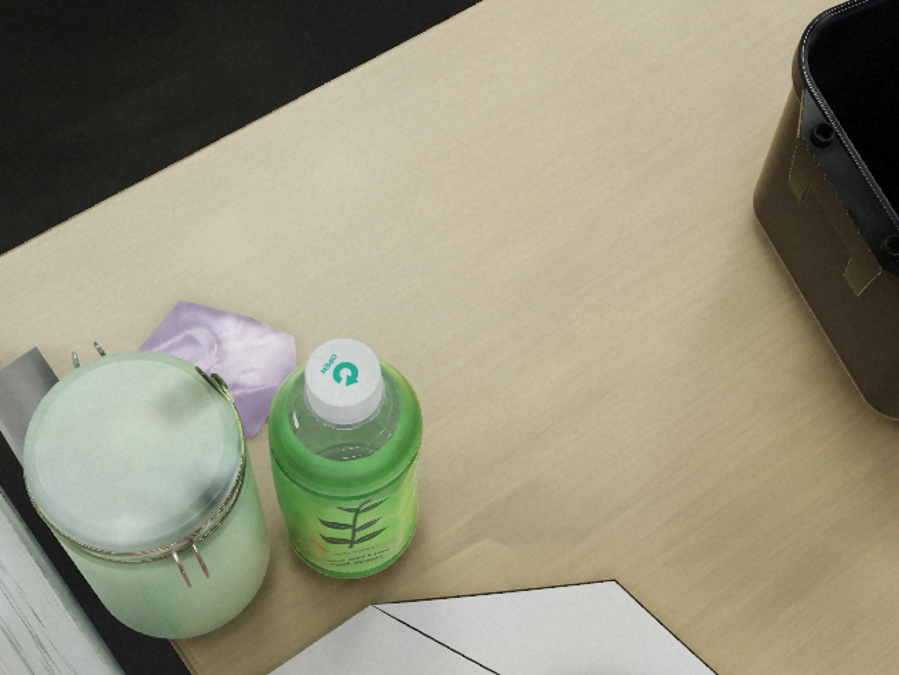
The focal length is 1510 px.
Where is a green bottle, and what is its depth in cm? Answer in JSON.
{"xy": [336, 423], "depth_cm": 60.6}
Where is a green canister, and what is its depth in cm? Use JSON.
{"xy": [117, 423], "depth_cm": 61.0}
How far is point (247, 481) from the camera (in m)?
0.643
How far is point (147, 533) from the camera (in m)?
0.595
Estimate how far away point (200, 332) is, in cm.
80.1
